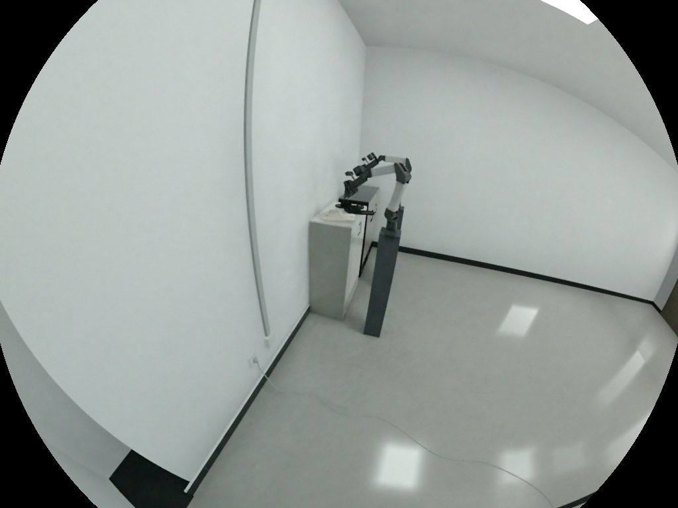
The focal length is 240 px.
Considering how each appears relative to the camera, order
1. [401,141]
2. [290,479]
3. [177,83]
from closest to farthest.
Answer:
[177,83] < [290,479] < [401,141]

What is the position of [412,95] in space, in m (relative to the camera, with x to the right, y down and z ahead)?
(0.917, -1.970, 2.457)

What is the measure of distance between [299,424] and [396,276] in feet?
6.620

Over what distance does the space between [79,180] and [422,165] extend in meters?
3.166

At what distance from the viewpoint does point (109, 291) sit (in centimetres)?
43.9

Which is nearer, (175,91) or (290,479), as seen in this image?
(175,91)

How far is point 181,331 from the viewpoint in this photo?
28.76 inches

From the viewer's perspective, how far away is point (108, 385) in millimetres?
404

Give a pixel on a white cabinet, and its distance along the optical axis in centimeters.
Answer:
[340, 248], 179.7 centimeters

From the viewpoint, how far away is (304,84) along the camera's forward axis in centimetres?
123.8

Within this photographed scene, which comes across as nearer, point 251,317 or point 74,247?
point 74,247

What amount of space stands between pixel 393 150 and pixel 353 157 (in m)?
0.568

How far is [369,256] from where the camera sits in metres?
3.217

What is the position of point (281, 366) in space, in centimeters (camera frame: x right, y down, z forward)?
(-42.4, 82.0, 160.2)

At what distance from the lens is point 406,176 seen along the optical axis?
134.7 cm

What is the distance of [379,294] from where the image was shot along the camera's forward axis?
1.737 m

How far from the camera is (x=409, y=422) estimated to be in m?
1.231

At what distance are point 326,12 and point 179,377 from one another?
2388 mm
